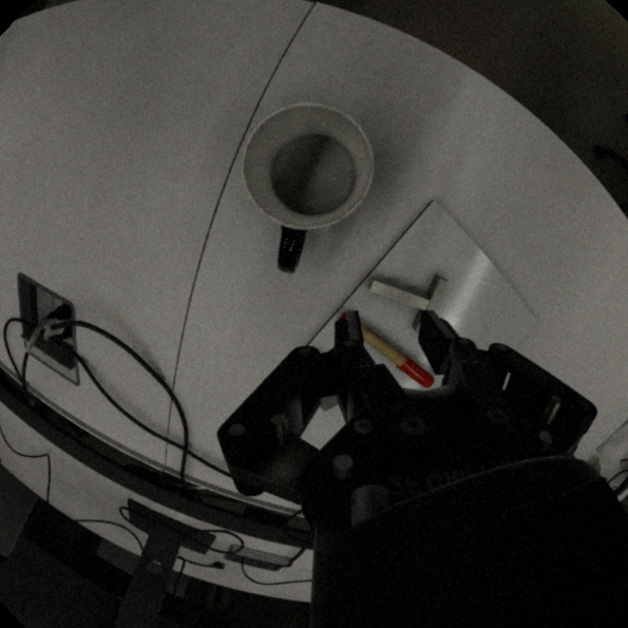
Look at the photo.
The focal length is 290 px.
**How much distance separates the camera from the surface at (x=595, y=179)? (Unit: meters)**
The surface at (x=595, y=179) sits about 0.214m away.

**For the log: distance between the black cup seen at (x=331, y=160) and the surface at (x=247, y=144)? (Unit: meters)**
It comes to 0.104m.

**Give the depth of the surface at (x=41, y=248) relative to the camera. (Unit: meters)**
0.280m, roughly.

**whats closer to the camera the black cup seen at (x=331, y=160) or the surface at (x=247, y=144)**
The surface at (x=247, y=144) is nearer.

**Is the surface at (x=43, y=184) nearer to the camera than the surface at (x=210, y=479), or the other way round?**
Looks like the surface at (x=43, y=184).

**Give me the range from the camera to the surface at (x=232, y=264). (Unit: meters)**
That's 0.284m.

